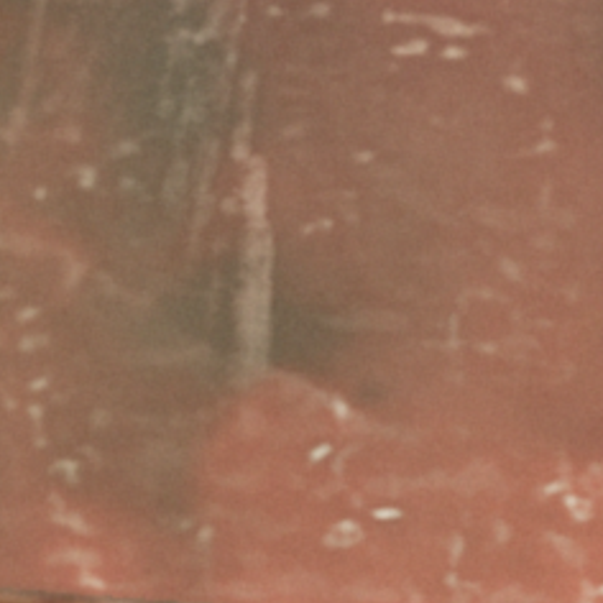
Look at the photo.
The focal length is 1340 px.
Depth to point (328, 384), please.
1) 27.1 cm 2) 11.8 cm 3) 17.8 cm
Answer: 3) 17.8 cm
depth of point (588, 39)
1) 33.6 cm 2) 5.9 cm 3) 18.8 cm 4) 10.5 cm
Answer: 3) 18.8 cm
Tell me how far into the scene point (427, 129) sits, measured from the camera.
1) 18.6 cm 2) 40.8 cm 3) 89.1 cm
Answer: 1) 18.6 cm
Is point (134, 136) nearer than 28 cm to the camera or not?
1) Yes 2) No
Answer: 1) Yes
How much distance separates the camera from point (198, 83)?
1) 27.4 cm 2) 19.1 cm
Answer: 2) 19.1 cm
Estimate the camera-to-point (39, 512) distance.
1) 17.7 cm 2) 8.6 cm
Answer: 1) 17.7 cm
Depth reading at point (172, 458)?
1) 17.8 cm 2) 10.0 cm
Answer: 1) 17.8 cm
